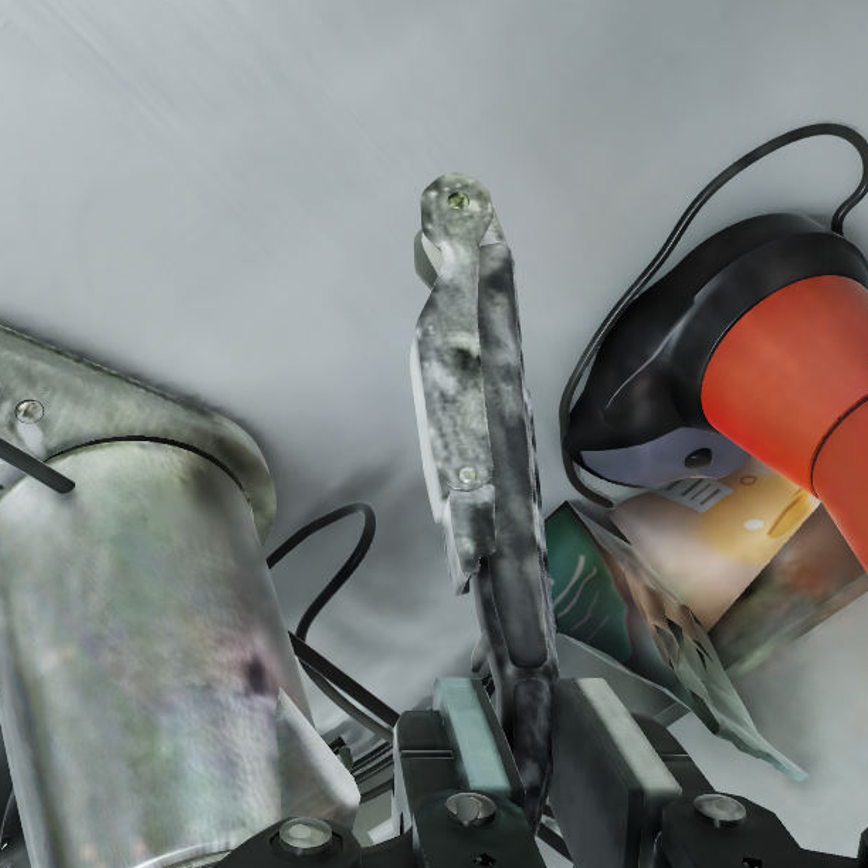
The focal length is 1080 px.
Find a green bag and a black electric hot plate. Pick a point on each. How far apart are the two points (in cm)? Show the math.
Green bag: at (617, 604), depth ≈ 60.4 cm
Black electric hot plate: at (664, 438), depth ≈ 60.7 cm
Difference across the image ≈ 9.7 cm
Depth difference = 60.7 - 60.4 = 0.3 cm
Total distance = √(difference across the image² + depth difference²) = √(9.7² + 0.3²) = 9.7 cm
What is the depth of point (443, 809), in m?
0.118
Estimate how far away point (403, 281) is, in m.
0.534
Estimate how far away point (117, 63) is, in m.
0.433
